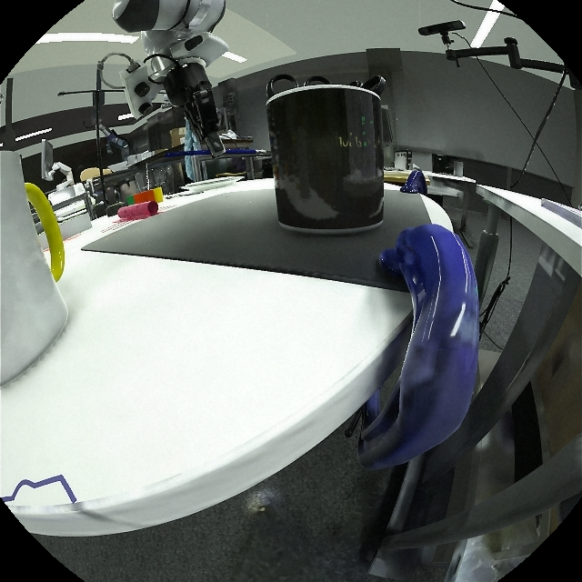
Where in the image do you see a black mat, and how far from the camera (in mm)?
(201, 234), 205 mm

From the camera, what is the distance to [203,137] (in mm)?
318

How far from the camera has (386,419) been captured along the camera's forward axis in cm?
10.4

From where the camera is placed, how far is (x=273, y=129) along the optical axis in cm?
14.5

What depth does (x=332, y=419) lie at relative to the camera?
6.6cm

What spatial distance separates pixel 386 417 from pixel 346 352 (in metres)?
0.061

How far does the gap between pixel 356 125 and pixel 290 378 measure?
146 mm

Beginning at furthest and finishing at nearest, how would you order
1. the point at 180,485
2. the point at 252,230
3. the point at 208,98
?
1. the point at 208,98
2. the point at 252,230
3. the point at 180,485

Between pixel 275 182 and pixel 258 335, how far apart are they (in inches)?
5.10

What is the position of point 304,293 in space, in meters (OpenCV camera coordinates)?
(0.006, 0.001, 0.104)

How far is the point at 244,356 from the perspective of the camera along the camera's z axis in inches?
2.90

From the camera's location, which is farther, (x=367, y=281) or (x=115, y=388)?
(x=367, y=281)

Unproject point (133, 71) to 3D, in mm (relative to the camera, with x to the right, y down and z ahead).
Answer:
(-212, -295, 184)

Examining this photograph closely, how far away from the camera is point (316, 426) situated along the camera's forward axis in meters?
0.061

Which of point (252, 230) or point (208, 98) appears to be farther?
point (208, 98)

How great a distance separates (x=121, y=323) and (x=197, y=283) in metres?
0.045

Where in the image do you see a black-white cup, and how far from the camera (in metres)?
(336,163), 0.136 metres

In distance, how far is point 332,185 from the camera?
0.143 m

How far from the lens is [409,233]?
84 mm

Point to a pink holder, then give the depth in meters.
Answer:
[129, 211], 0.416 meters
